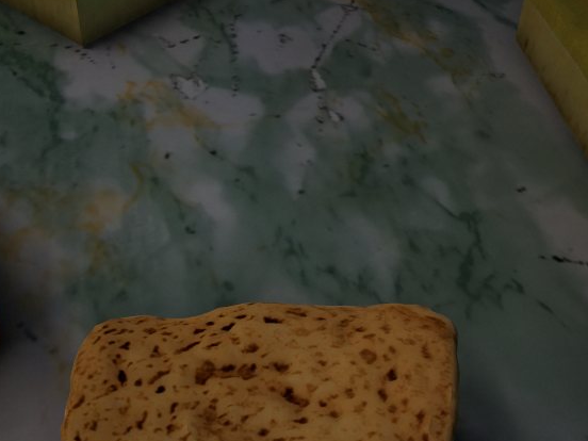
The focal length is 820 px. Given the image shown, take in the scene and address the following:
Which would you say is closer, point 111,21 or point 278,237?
point 278,237

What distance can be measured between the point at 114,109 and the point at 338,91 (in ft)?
0.202

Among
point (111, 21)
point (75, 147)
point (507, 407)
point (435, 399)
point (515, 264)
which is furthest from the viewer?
point (111, 21)

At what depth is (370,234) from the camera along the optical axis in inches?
7.42

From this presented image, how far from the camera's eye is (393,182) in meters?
0.202

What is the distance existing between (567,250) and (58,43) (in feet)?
0.509

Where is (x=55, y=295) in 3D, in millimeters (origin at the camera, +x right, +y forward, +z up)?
(-50, 173, -16)

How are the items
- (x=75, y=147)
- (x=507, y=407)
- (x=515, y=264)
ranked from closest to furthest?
(x=507, y=407) → (x=515, y=264) → (x=75, y=147)

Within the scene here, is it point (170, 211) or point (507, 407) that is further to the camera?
point (170, 211)

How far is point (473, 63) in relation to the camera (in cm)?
24.2

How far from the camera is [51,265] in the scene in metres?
0.179

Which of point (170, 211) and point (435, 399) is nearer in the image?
point (435, 399)

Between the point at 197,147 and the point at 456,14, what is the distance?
0.343 feet

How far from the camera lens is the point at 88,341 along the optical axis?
0.408 feet

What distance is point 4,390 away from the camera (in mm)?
155

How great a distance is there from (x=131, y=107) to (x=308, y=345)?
11.5 cm

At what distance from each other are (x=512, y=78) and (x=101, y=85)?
11.7 cm

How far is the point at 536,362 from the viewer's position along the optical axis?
16.4 cm

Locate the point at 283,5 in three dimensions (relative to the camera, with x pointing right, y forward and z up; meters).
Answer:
(-0.003, 0.263, 0.069)

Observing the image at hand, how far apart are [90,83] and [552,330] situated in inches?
5.47

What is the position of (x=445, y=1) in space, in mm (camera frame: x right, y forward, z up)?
(50, 268, 72)

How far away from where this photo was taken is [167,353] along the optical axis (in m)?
0.125

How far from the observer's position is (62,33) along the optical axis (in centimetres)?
24.4
